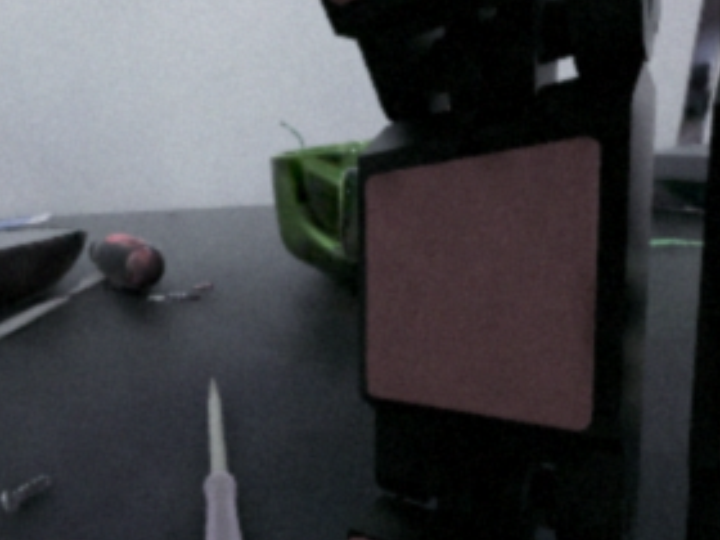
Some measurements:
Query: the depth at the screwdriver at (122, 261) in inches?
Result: The screwdriver at (122, 261) appears at a camera distance of 10.1 inches.
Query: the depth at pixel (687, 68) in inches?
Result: Pixel (687, 68) appears at a camera distance of 21.1 inches.
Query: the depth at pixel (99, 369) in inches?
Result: Pixel (99, 369) appears at a camera distance of 6.9 inches.
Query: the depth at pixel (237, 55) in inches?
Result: Pixel (237, 55) appears at a camera distance of 23.7 inches.
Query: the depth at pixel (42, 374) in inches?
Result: Pixel (42, 374) appears at a camera distance of 6.6 inches.
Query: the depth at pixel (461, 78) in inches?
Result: Pixel (461, 78) appears at a camera distance of 2.8 inches.
